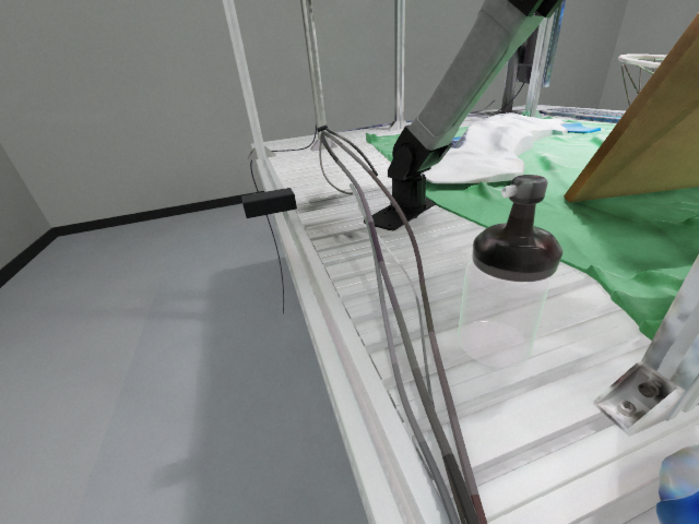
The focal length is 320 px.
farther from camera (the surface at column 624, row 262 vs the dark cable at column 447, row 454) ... the surface at column 624, row 262
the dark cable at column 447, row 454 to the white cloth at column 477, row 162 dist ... 27.0 in
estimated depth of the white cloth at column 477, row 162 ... 29.6 in
